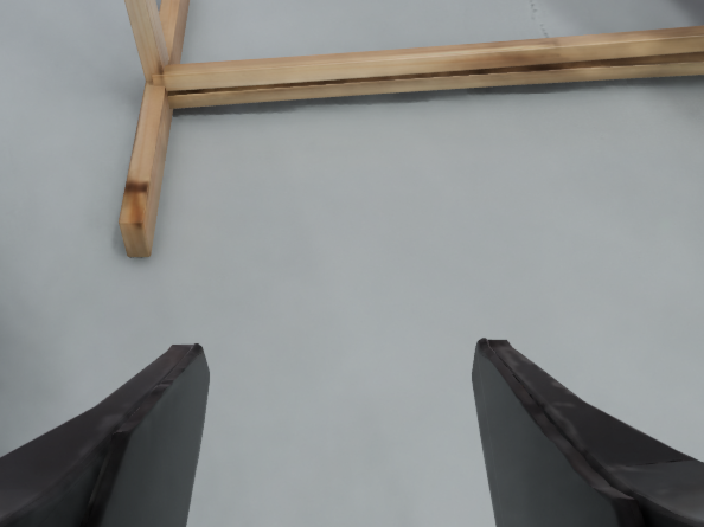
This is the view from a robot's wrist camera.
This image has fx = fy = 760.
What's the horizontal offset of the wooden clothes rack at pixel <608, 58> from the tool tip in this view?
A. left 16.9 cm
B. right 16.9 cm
B. right 16.9 cm
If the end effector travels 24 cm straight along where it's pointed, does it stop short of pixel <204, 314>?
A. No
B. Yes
A. No
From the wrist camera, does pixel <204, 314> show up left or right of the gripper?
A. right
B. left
B. left
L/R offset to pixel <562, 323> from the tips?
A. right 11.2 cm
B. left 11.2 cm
A. right 11.2 cm
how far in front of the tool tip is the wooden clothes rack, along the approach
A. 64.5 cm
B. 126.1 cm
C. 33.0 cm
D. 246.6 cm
C. 33.0 cm
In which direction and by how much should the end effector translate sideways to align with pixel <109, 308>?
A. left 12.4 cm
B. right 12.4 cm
A. left 12.4 cm
